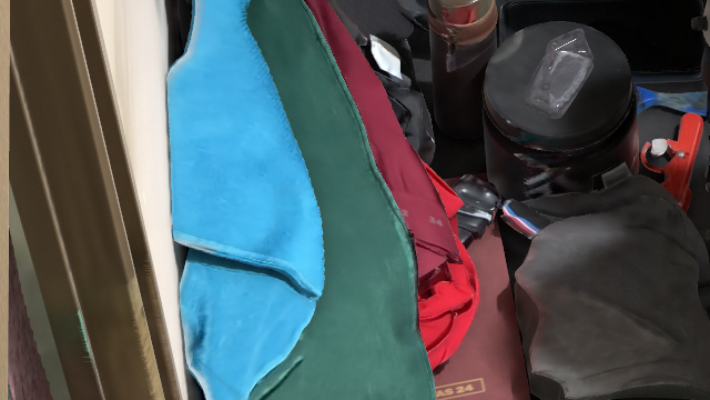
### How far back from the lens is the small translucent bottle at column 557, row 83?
2.10 m

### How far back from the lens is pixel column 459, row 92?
2.19 m

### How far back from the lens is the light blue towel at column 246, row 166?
2.03 m

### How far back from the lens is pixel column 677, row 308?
2.05 m

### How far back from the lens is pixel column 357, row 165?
2.07 m

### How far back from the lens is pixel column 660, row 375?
2.00 m

